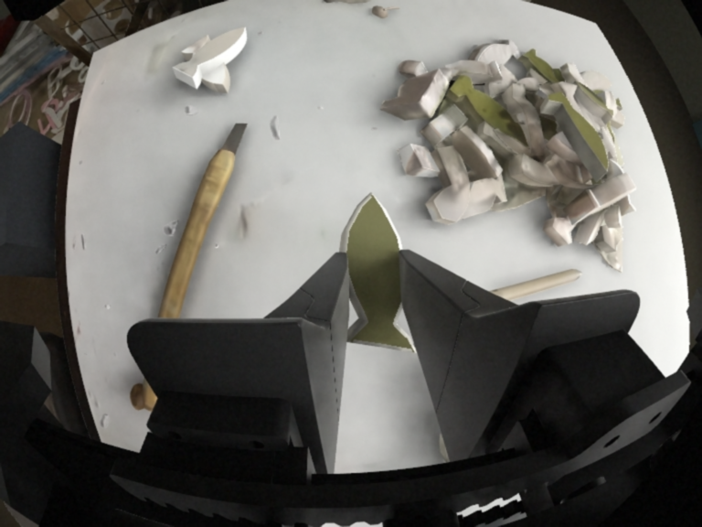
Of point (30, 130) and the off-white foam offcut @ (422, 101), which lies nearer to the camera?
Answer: Between the off-white foam offcut @ (422, 101) and point (30, 130), the nearer to the camera turns out to be the off-white foam offcut @ (422, 101).
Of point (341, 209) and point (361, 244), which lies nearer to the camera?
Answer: Between point (361, 244) and point (341, 209), the nearer to the camera turns out to be point (361, 244).
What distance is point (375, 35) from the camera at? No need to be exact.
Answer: The camera sees point (375, 35) at a depth of 19 cm.
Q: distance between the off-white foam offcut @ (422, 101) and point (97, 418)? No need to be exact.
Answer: The Euclidean distance from the off-white foam offcut @ (422, 101) to point (97, 418) measures 32 cm.
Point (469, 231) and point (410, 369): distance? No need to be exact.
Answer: The 3D distance between point (469, 231) and point (410, 369) comes to 9 cm.
